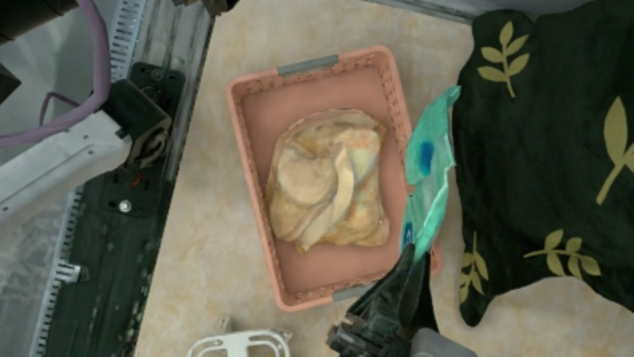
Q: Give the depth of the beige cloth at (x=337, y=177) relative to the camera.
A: 78.8 centimeters
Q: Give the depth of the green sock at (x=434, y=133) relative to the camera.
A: 52.6 centimeters
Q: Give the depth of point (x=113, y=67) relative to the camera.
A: 86.5 centimeters
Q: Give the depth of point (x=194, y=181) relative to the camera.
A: 82.6 centimeters
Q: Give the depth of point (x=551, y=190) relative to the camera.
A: 73.8 centimeters
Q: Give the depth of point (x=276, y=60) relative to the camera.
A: 83.4 centimeters
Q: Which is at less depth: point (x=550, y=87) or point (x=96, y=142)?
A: point (x=96, y=142)
